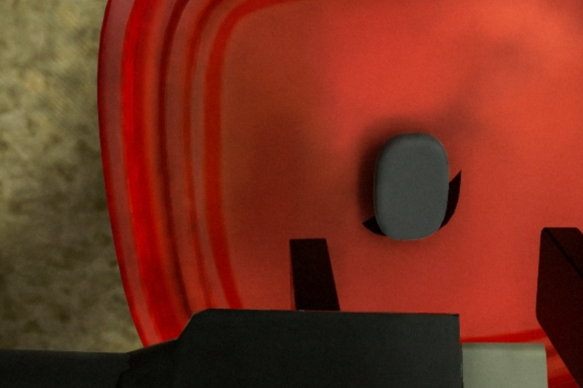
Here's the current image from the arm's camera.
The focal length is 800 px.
Aiming the end effector at point (426, 11) requires, in the camera image, a move up.
The distance separating point (66, 153) from the fingertips is 14 centimetres.
Ignoring sideways offset, point (158, 258) is ahead of the fingertips along the approach axis by 5 centimetres.
Along the tool axis, point (426, 11) sits beyond the tool tip by 4 centimetres.
The off-center distance of point (158, 258) from the gripper centerline is 6 centimetres left.
